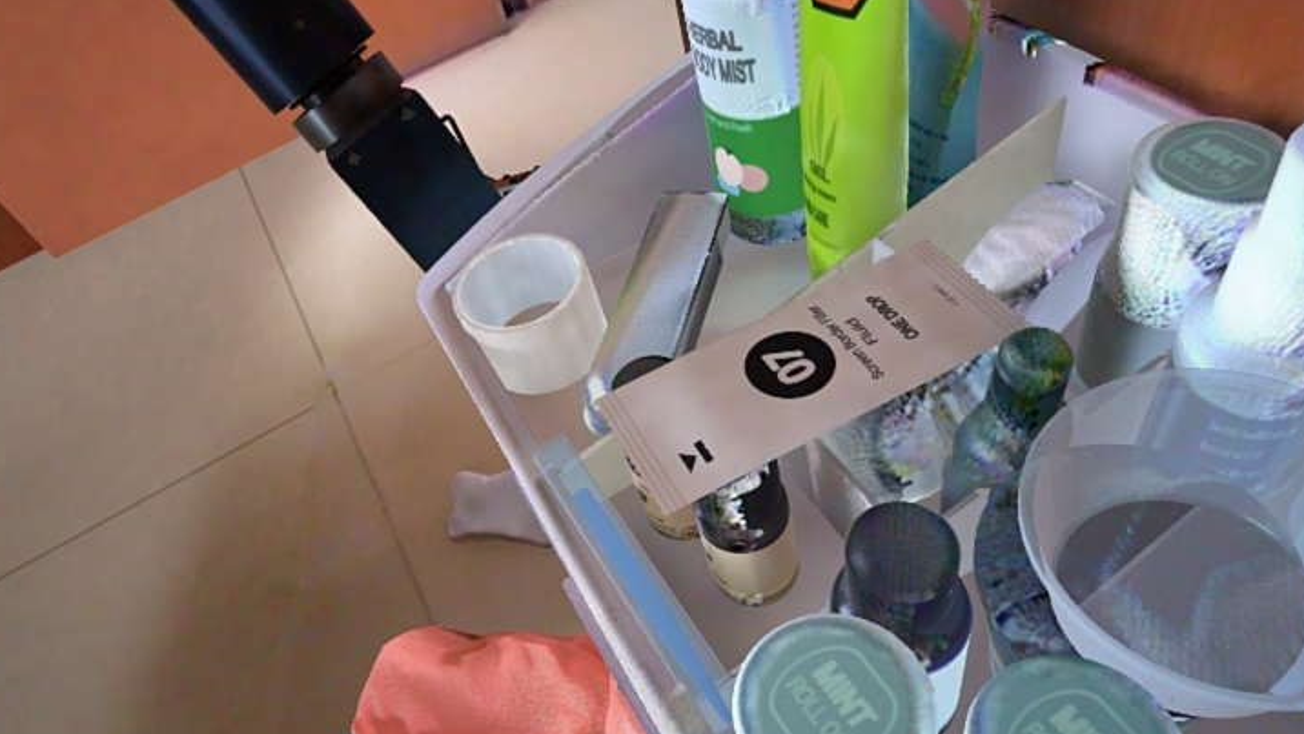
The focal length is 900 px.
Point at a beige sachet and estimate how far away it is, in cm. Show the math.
Location: (842, 359)
Edges: (630, 458), (977, 280)
Apparent size = √((977 - 630)² + (458 - 280)²) = 390 px
Actual size ≈ 9.5 cm
Distance = focal length × actual size / apparent size = 900 × 9.5 / 390 = 21.9 cm
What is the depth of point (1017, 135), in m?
0.252
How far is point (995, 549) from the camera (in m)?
0.180
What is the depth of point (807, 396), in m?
0.203
